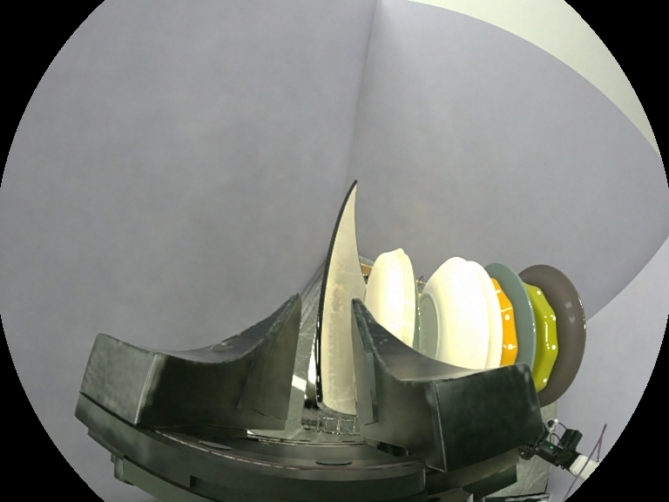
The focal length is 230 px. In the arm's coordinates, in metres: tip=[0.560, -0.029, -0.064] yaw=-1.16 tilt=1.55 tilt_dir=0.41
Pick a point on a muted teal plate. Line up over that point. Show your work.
Muted teal plate: pixel (507, 283)
Where the gripper would land: (322, 305)
Offset right in the image ≈ 0.221 m
Offset up in the image ≈ 0.055 m
Image right, in the arm's axes = (cos(yaw), sin(yaw)) = (cos(-1.16), sin(-1.16)) = (0.399, -0.917)
Image up, in the arm's axes = (-sin(yaw), cos(yaw)) = (0.917, 0.399)
Move = offset right × image right + offset up × image up = 0.221 × (0.399, -0.917) + 0.055 × (0.917, 0.399) = (0.139, -0.181) m
Goal = tip + move = (0.560, -0.029) + (0.139, -0.181) = (0.699, -0.210) m
Distance to move = √(0.139² + (-0.181)²) = 0.228 m
Lined up to begin with (within 0.02 m)? 0.228 ≥ 0.02, so no
